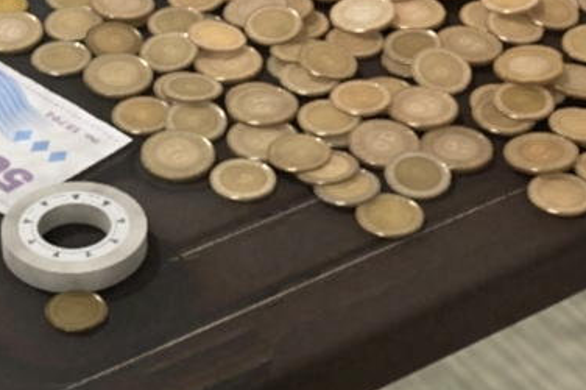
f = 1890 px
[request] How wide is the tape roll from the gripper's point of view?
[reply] 5.0 cm
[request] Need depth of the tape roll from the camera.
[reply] 64.3 cm
